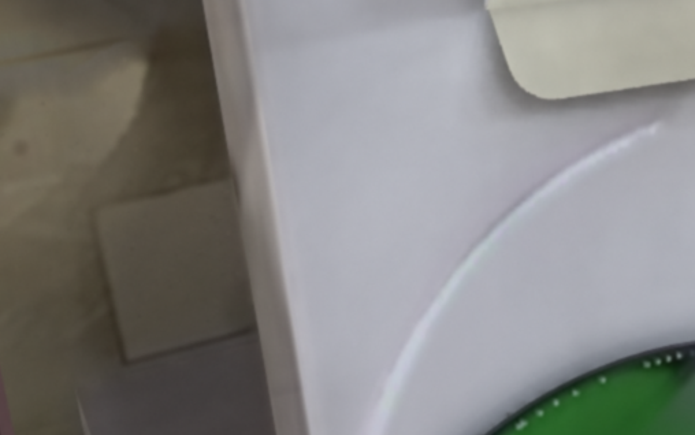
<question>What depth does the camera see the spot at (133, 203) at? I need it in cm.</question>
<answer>114.4</answer>
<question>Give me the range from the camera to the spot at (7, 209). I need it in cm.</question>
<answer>111.8</answer>
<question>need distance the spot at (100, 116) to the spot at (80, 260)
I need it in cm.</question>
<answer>11.0</answer>
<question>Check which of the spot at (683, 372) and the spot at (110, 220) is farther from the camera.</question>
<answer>spot at (110, 220)</answer>
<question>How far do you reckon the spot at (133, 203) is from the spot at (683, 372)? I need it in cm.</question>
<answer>89.0</answer>
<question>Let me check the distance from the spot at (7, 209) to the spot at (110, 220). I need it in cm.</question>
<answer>7.5</answer>
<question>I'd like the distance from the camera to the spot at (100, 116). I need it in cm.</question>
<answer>111.9</answer>
